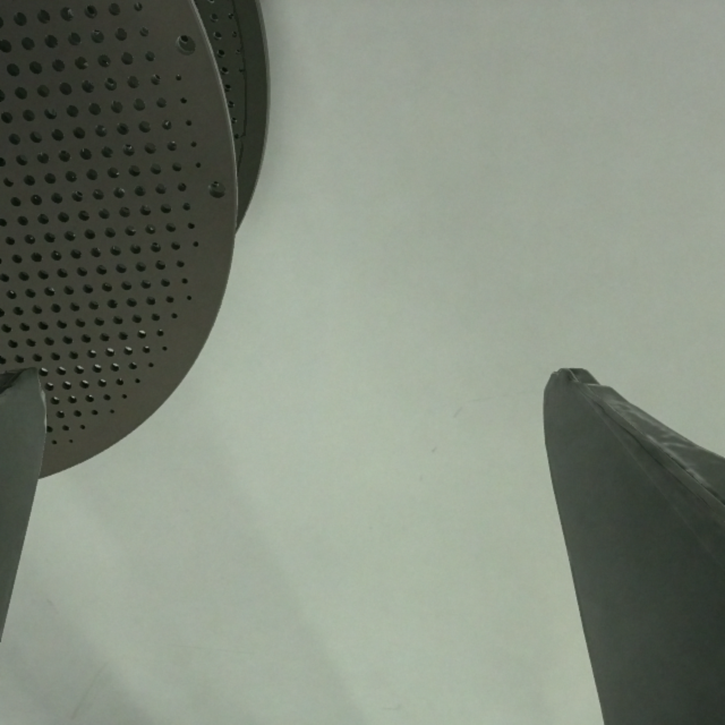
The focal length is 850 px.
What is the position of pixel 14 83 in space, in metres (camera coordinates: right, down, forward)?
(-0.070, -0.056, 0.170)

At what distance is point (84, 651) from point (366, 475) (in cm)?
17.6

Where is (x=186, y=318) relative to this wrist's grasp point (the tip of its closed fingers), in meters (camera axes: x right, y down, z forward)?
(-0.031, -0.009, 0.063)

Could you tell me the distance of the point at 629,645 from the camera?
0.373 feet

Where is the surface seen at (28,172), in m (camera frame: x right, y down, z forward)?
(-0.071, -0.040, 0.181)

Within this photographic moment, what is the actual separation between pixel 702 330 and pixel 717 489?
202 millimetres

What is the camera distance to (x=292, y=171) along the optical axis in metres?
0.251

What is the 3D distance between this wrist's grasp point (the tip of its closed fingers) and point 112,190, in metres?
0.070

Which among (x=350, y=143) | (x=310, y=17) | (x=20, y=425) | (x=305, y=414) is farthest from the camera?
(x=305, y=414)

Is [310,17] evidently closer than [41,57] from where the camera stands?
No

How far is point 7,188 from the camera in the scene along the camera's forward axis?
0.601ft

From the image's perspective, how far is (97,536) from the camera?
34.8 cm

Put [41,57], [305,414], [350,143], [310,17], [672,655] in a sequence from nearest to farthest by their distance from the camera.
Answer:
1. [672,655]
2. [41,57]
3. [310,17]
4. [350,143]
5. [305,414]

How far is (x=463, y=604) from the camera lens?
14.48 inches

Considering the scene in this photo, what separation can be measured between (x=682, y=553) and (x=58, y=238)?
0.149 meters

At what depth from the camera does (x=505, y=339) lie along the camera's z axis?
284 mm

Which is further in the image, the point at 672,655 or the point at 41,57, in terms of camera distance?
the point at 41,57

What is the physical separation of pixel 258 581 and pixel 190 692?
0.093 m

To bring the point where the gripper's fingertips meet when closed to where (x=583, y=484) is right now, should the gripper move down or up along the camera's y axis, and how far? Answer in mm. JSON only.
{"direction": "down", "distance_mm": 20}

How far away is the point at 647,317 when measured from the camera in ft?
0.911

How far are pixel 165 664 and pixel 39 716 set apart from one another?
3.36 inches

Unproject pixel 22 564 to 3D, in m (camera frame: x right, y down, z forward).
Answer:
(-0.144, 0.086, 0.360)

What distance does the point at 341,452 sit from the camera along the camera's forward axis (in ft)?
1.039

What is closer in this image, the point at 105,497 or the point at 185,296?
the point at 185,296

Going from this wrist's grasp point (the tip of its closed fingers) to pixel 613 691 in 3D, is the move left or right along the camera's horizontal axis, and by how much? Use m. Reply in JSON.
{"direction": "right", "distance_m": 0.047}

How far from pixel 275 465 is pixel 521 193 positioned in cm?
13.8

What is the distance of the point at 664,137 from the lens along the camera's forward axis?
0.793ft
